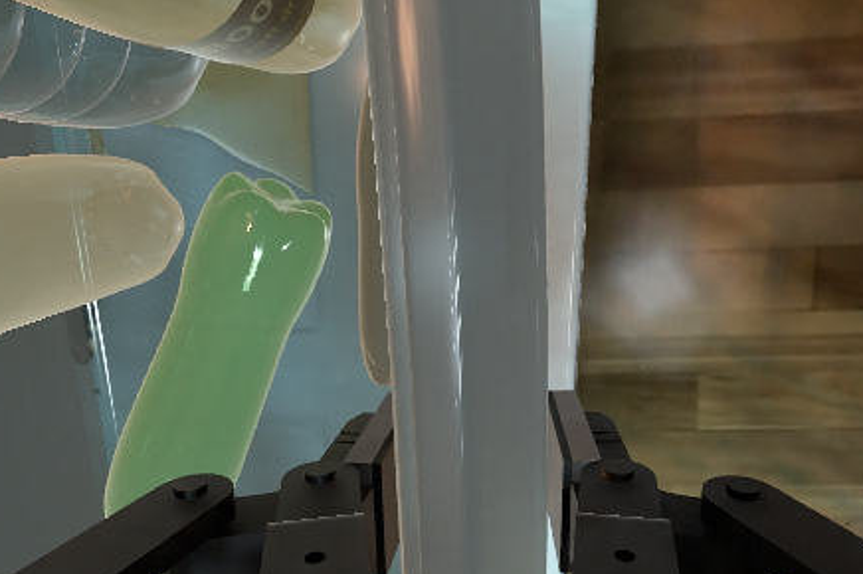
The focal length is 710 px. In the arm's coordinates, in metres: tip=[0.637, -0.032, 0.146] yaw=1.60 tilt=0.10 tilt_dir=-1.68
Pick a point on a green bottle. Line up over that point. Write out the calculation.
Green bottle: pixel (276, 246)
Going straight down, the gripper lands at: (526, 262)
Error right in the image ~ -0.099 m
Error up in the image ~ 0.019 m
Image right, in the arm's axes = (cos(yaw), sin(yaw)) = (cos(1.60), sin(1.60)) = (-0.029, 1.000)
Image up, in the arm's axes = (-sin(yaw), cos(yaw)) = (-1.000, -0.029)
Move = error right * image right + error up * image up = -0.099 * (-0.029, 1.000) + 0.019 * (-1.000, -0.029) = (-0.016, -0.100) m
New position = tip + move = (0.637, -0.032) + (-0.016, -0.100) = (0.621, -0.132) m
Length of the move = sqrt((-0.016)**2 + (-0.100)**2) = 0.101 m
Lined up before the move (within 0.02 m)? 0.101 >= 0.02, so no
